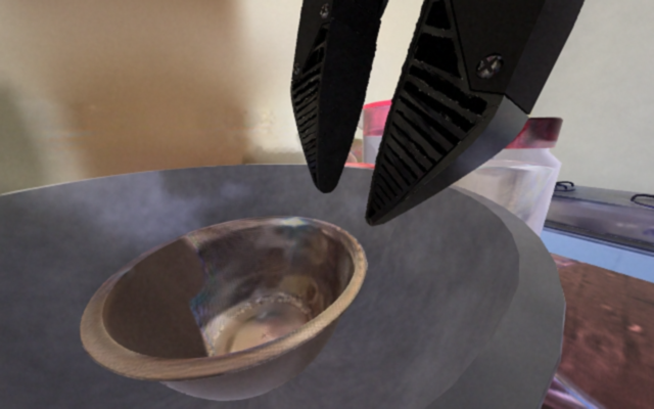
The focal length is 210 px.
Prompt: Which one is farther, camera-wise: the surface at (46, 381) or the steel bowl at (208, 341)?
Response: steel bowl at (208, 341)

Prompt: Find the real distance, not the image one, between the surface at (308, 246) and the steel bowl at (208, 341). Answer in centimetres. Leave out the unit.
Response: 12.1

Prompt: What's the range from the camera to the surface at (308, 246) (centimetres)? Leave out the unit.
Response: 23.7

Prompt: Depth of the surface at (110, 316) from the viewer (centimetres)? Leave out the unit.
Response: 11.9

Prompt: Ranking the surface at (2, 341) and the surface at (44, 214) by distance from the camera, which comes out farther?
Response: surface at (44, 214)

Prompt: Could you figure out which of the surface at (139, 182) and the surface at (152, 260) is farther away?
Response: surface at (139, 182)

